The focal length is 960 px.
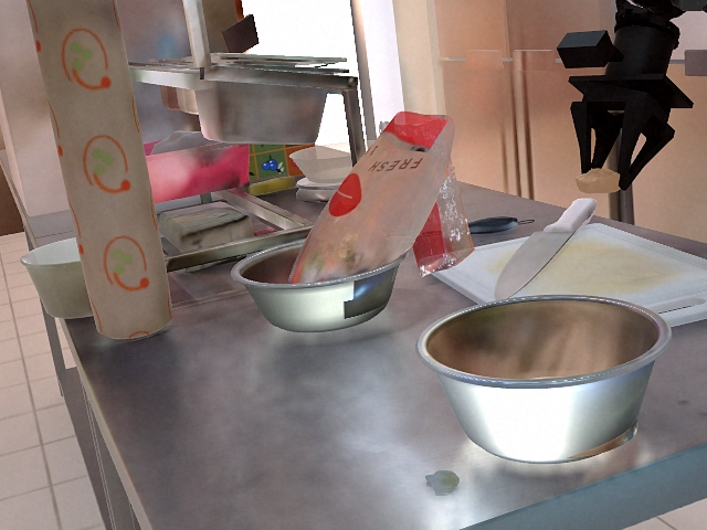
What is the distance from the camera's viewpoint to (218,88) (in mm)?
1128

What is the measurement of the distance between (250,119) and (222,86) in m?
0.05

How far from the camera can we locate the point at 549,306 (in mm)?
752

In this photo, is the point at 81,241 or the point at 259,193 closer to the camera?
the point at 81,241

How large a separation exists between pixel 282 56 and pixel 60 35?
279 millimetres

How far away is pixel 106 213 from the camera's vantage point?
0.98m

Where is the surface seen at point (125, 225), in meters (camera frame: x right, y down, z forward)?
(-0.235, -0.040, 0.987)

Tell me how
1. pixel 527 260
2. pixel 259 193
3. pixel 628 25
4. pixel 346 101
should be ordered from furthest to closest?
1. pixel 259 193
2. pixel 346 101
3. pixel 527 260
4. pixel 628 25

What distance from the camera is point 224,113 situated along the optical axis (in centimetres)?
113.4

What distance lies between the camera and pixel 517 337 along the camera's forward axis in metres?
0.75

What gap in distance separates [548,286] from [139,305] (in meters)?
0.43

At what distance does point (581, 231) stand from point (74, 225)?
1.978 feet

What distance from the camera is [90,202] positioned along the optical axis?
0.98 meters

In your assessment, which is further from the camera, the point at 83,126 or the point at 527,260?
the point at 527,260

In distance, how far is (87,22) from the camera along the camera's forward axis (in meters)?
0.94

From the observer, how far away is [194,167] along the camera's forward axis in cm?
145.9

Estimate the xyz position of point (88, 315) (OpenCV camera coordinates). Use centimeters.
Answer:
(-31.1, 5.9, 112.4)

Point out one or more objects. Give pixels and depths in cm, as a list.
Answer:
- steel bowl (537,420): 61.8 cm
- tall beige patterned cylinder (117,283): 99.9 cm
- metal rack (303,80): 111.9 cm
- flat tan chicken (599,182): 89.6 cm
- white handled kitchen knife (528,263): 106.7 cm
